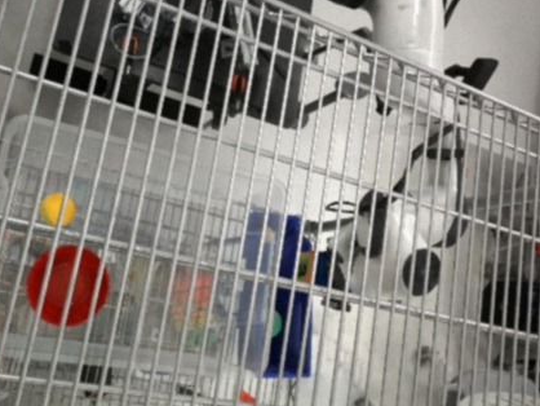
Operator: How far does the spot at (89, 389) lie from the point of view of this shot?
1. 1.6 ft 2. 0.8 ft
Robot: 1
Operator: Depth of the spot at (455, 207) from the viewer?
1. 3.3 ft 2. 1.5 ft 3. 0.7 ft
Robot: 1
Operator: The spot at (277, 330) vs the spot at (318, 332): is the first one nearer the camera?
1. No 2. Yes
Robot: 2
Operator: Check: the spot at (423, 401) nearer than 6.5 ft to camera?
1. Yes 2. No
Robot: 2
Operator: depth of the spot at (65, 283)
1. 9.9 ft 2. 4.1 ft 3. 6.4 ft
Robot: 2
Operator: Find out if the spot at (390, 228) is farther than 7 ft from the camera
1. No 2. Yes
Robot: 1
